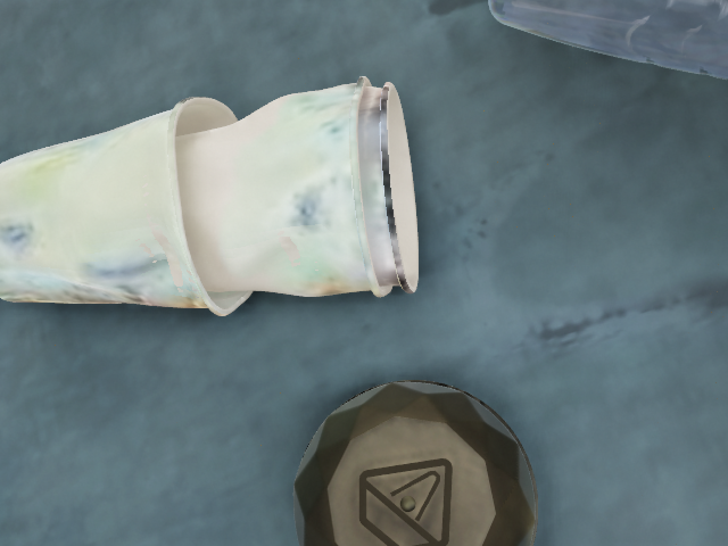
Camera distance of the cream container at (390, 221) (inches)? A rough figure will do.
That's 10 inches.

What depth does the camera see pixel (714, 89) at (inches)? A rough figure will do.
The camera is 13 inches from pixel (714, 89).

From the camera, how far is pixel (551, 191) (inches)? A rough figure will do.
It's about 12 inches away.

